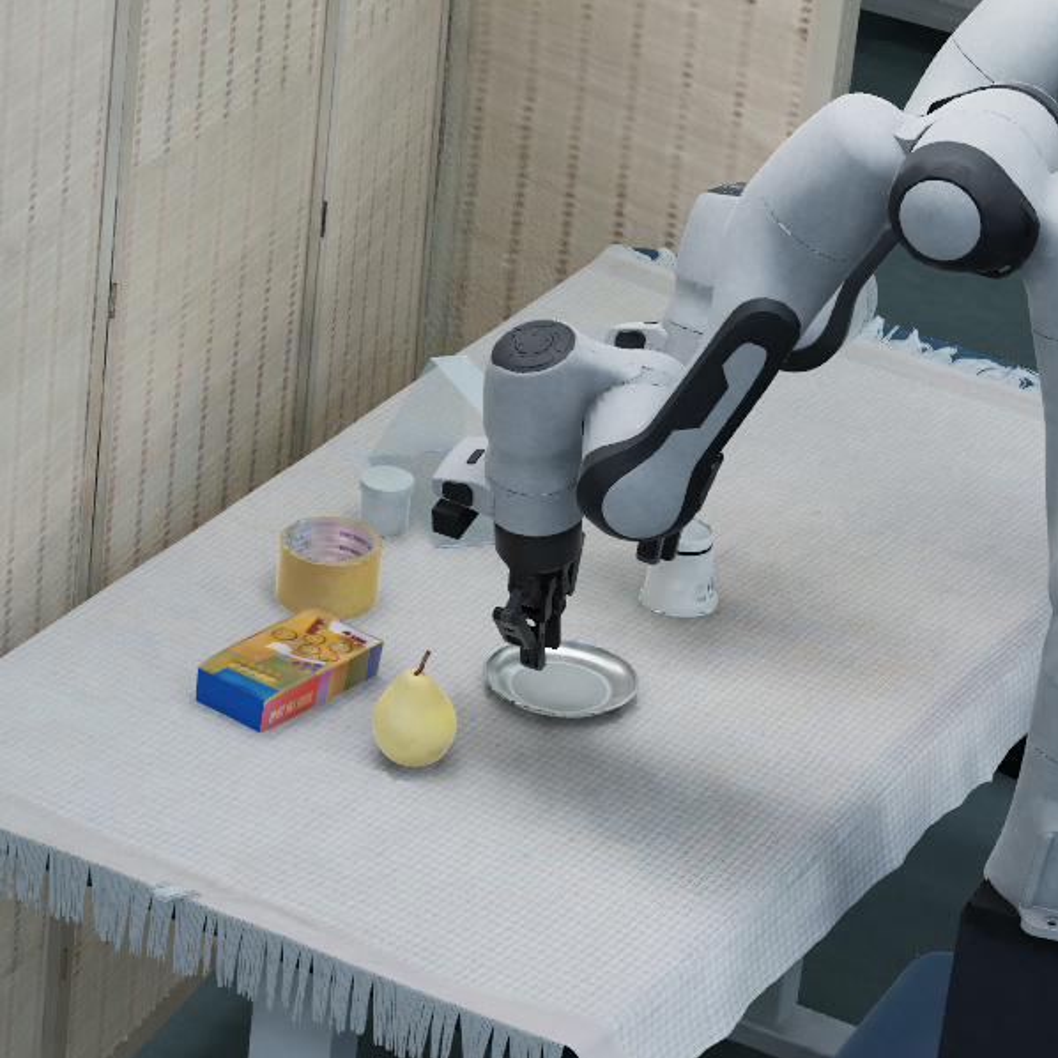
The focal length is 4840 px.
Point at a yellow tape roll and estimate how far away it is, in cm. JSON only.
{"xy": [349, 577], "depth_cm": 433.1}
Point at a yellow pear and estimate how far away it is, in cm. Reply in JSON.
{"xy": [398, 724], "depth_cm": 410.3}
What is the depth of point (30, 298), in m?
4.223
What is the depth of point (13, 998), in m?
4.606
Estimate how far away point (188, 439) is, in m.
4.670
